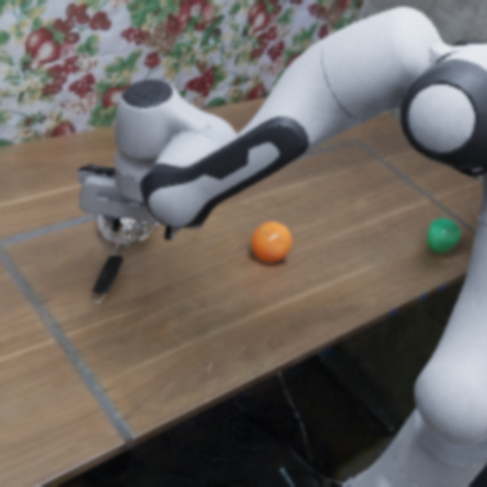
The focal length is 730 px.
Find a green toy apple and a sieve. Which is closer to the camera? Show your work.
Green toy apple: pixel (442, 239), depth ~ 160.1 cm
Sieve: pixel (112, 269), depth ~ 131.0 cm
Compare the depths: 131.0 < 160.1
Closer: sieve
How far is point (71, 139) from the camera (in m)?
1.62
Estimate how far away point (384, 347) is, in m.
2.36
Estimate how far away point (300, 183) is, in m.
1.72
